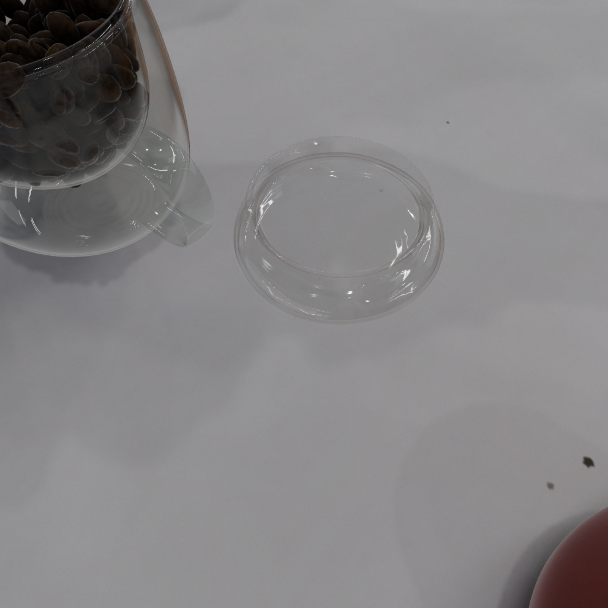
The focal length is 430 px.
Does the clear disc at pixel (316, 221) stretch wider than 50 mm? yes
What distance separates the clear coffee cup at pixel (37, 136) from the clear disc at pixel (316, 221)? roughly 105 mm
